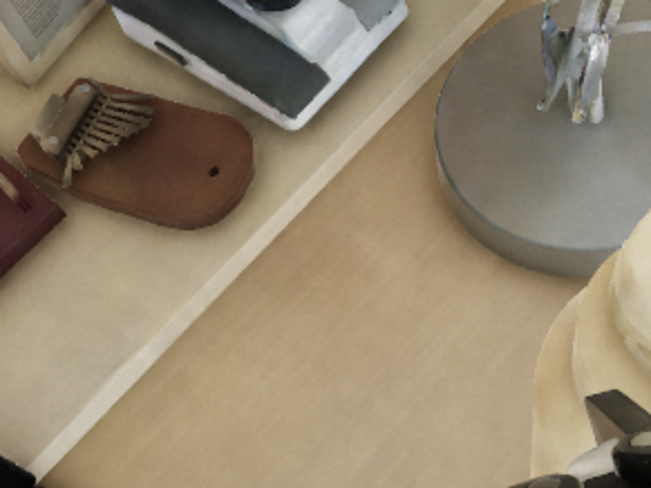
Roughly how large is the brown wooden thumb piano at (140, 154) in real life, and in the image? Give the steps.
True size ≈ 14.1 cm
Edge pixels: (31, 125), (250, 185)
Apparent size = sqrt((250 - 31)^2 + (185 - 125)^2) = 227 px
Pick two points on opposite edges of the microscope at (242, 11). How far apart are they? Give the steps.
True size ≈ 18.0 cm
Edge pixels: (114, 11), (406, 11)
Apparent size = 406 - 114 = 292 px
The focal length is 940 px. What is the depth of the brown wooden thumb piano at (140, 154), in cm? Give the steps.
Distance from the camera = focal length * true size / apparent size = 940 * 14.1 / 227 = 58.4 cm
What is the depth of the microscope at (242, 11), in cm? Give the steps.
Distance from the camera = focal length * true size / apparent size = 940 * 18.0 / 292 = 57.9 cm
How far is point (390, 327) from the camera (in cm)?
52.5
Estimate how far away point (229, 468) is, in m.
0.503
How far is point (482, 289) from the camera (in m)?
0.526
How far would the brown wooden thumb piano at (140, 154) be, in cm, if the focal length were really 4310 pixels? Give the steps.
Distance from the camera = focal length * true size / apparent size = 4310 * 14.1 / 227 = 267.7 cm
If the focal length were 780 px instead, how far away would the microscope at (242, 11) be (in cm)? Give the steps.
Distance from the camera = focal length * true size / apparent size = 780 * 18.0 / 292 = 48.1 cm
